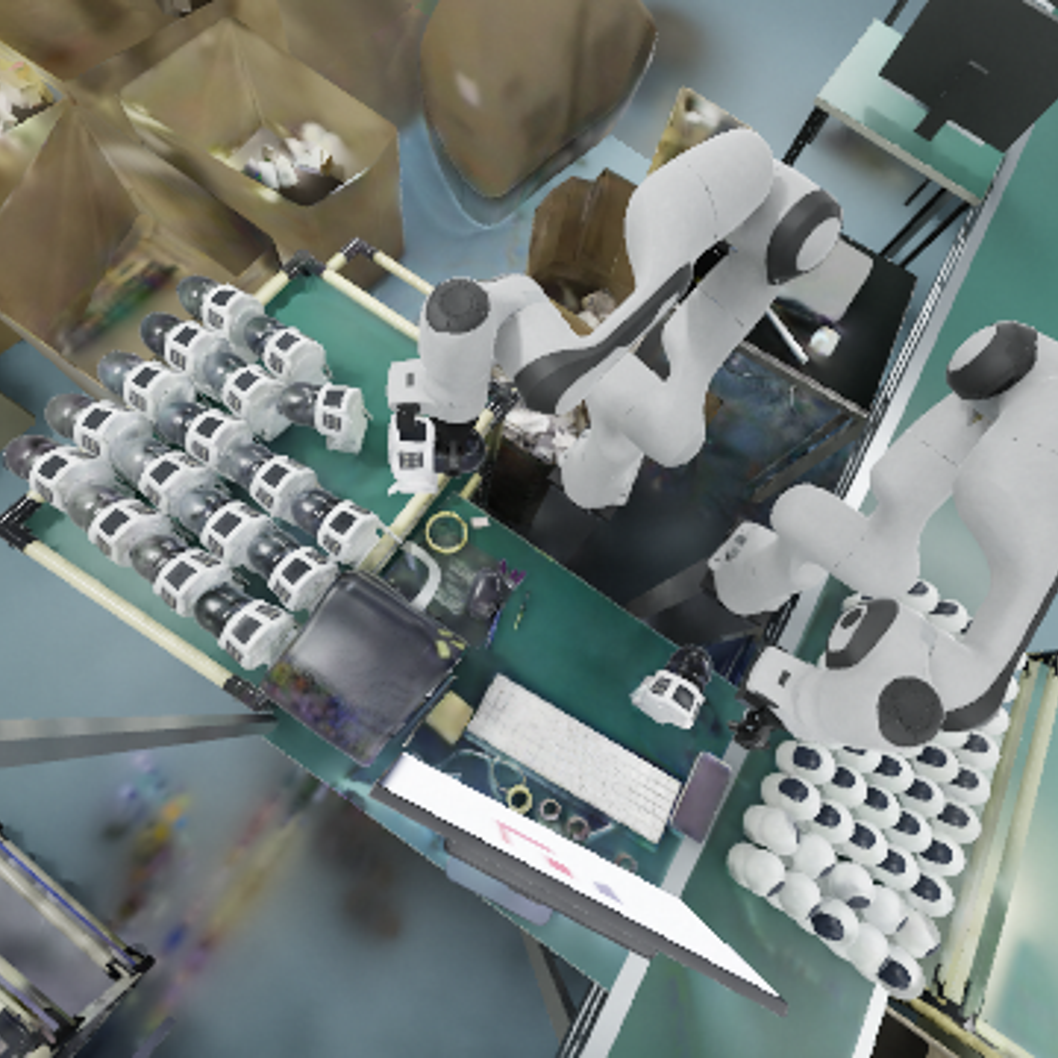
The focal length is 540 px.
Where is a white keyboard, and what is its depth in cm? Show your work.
Location: (586, 750)
Edge pixels: (482, 702), (669, 814)
Size in pixels = sqrt((669 - 482)^2 + (814 - 702)^2) = 218 px
Real size: about 42.2 cm
Distance = focal length * real size / size in pixels = 540 * 42.2 / 218 = 104.5 cm
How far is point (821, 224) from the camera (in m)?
0.68
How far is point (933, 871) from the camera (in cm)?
104.5
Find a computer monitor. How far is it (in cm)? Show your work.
Location: (515, 865)
Edge pixels: (373, 787), (787, 1007)
Size in pixels = sqrt((787 - 373)^2 + (1007 - 787)^2) = 469 px
Real size: about 55.3 cm
Distance = focal length * real size / size in pixels = 540 * 55.3 / 469 = 63.7 cm
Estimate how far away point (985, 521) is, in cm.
61.8
